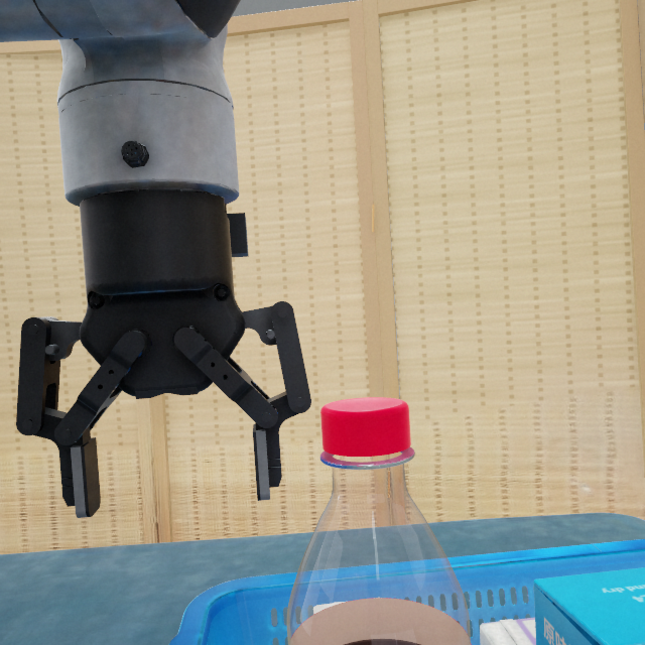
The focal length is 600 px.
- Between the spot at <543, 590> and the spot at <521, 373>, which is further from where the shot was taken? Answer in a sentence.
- The spot at <521, 373> is further.
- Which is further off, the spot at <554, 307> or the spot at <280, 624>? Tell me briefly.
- The spot at <554, 307>, I'd say.
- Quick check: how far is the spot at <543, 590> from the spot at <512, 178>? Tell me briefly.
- Approximately 106.3 cm.
